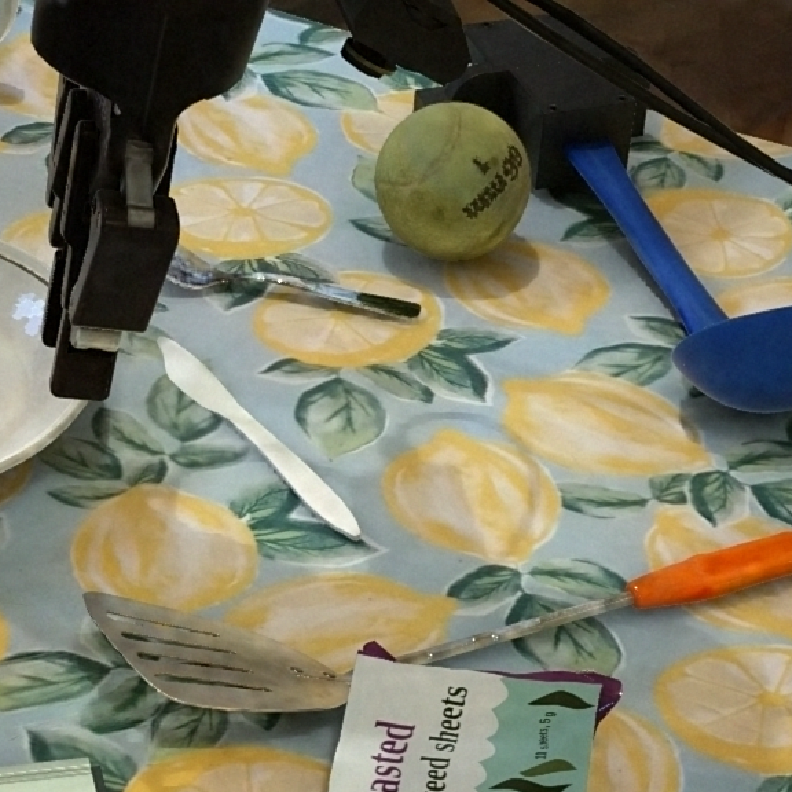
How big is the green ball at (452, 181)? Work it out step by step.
Physical size: about 6.8 cm
Endpoints: (452, 100), (452, 260)
Size in the image = 260 - 100 = 160 px
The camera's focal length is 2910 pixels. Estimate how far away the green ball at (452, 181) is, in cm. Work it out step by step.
Depth = focal length * physical size / size in the image = 2910 * 6.8 / 160 = 123.7 cm
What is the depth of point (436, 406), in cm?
117.7
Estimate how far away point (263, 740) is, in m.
1.001
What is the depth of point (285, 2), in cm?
217.2
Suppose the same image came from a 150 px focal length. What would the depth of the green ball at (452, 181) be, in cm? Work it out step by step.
Depth = focal length * physical size / size in the image = 150 * 6.8 / 160 = 6.4 cm
